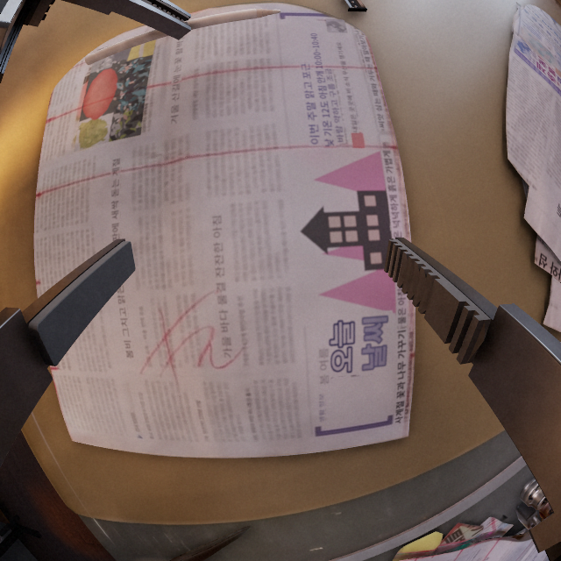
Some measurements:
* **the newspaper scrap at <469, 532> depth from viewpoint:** 21.0 cm
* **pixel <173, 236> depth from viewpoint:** 18.9 cm
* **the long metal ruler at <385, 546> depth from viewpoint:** 20.8 cm
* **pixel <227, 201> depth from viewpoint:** 18.8 cm
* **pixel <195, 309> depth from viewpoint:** 18.9 cm
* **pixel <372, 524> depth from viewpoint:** 21.1 cm
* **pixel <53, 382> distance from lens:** 19.9 cm
